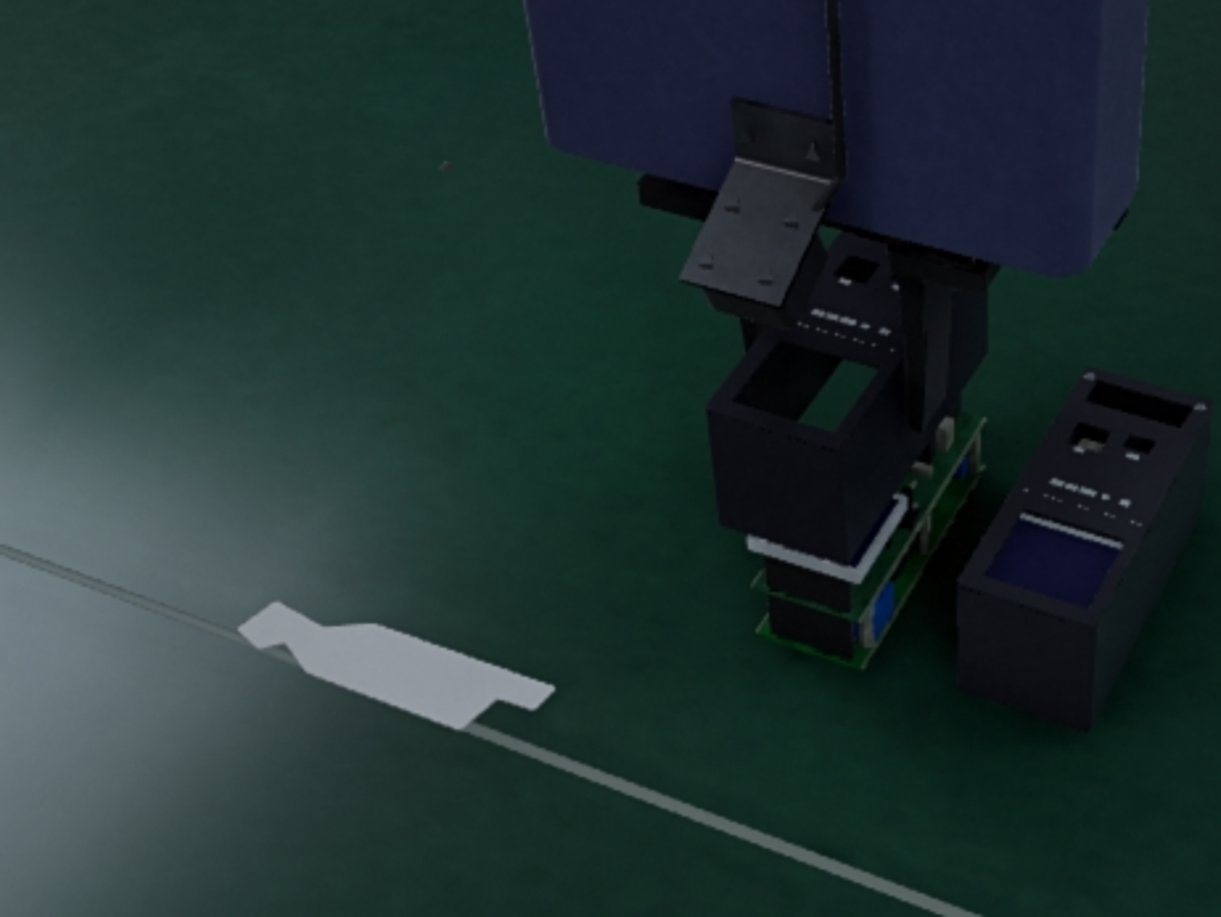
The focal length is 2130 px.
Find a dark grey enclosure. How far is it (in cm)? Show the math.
Position in the image: (1016, 648)
Edge pixels: (1000, 702), (1161, 385)
Size in pixels = √((1161 − 1000)² + (702 − 385)²) = 356 px
Physical size ≈ 10.5 cm
Depth = focal length × physical size ÷ size in pixels = 2130 × 10.5 ÷ 356 = 62.8 cm
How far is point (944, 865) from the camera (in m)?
0.553
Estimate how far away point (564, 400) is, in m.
0.694
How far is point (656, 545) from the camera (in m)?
0.643
